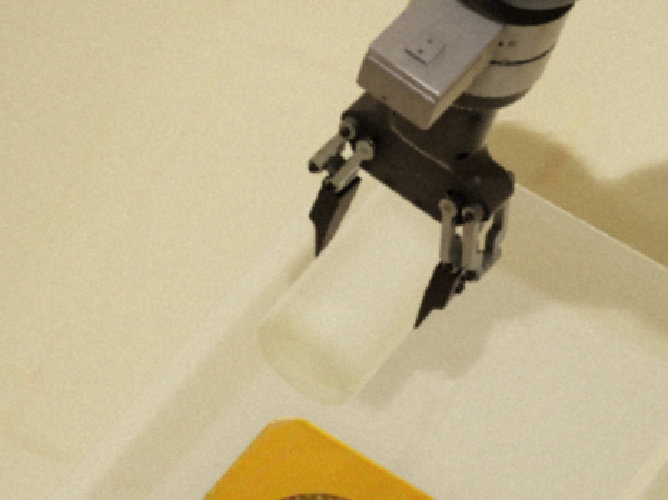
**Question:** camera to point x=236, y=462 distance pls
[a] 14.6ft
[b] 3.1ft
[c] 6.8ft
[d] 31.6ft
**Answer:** c

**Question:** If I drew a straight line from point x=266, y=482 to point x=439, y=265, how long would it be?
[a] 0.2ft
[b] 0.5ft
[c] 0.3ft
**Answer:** b

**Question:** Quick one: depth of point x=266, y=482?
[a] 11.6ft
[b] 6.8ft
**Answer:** b

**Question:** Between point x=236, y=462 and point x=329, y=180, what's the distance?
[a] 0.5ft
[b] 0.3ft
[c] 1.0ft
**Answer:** a

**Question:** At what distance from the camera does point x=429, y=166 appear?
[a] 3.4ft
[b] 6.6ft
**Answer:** b

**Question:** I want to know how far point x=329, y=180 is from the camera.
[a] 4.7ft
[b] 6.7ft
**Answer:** b

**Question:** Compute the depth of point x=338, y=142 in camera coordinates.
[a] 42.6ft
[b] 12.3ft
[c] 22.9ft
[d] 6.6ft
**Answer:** d

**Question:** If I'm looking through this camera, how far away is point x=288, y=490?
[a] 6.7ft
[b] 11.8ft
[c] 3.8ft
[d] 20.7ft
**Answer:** a

